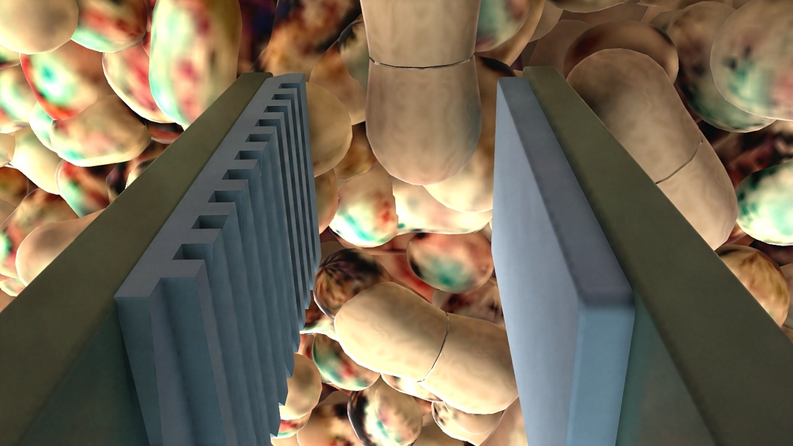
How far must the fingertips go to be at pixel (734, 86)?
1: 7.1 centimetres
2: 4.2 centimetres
2
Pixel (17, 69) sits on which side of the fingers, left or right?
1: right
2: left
2
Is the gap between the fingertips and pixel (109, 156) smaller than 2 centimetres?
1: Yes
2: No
2
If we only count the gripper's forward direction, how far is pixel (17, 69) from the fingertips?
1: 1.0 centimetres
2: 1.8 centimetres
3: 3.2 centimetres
3
